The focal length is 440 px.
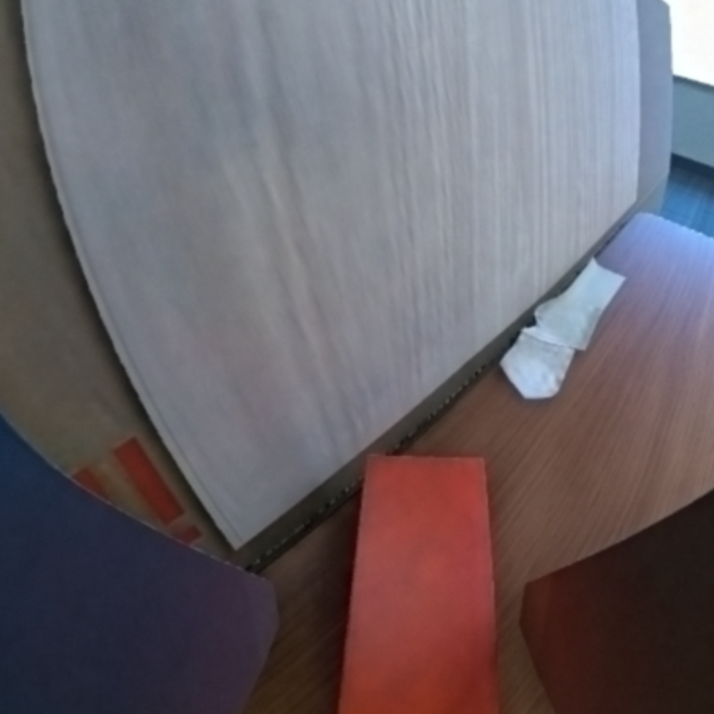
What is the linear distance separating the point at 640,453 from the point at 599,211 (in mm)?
136

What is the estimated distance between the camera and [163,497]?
79 millimetres

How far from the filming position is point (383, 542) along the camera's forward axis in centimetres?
8.8

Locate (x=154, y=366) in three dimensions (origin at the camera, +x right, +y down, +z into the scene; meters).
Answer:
(-0.034, 0.002, 0.068)

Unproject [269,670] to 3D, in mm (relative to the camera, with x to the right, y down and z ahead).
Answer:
(-20, 68, 78)

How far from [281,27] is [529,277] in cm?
12.4

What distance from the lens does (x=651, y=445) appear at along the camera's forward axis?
0.364 feet

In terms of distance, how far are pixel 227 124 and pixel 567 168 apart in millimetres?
141

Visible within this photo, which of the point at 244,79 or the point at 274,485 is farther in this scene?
the point at 274,485

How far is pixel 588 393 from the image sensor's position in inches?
5.11

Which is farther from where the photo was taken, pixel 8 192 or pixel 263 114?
pixel 263 114

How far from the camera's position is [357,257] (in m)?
0.090

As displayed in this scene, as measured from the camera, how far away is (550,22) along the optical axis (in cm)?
10.9

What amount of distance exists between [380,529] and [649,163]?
327mm

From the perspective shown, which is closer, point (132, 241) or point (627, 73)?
point (132, 241)

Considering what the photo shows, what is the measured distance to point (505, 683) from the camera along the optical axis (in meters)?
0.072

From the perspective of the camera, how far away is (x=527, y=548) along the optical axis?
0.095 metres
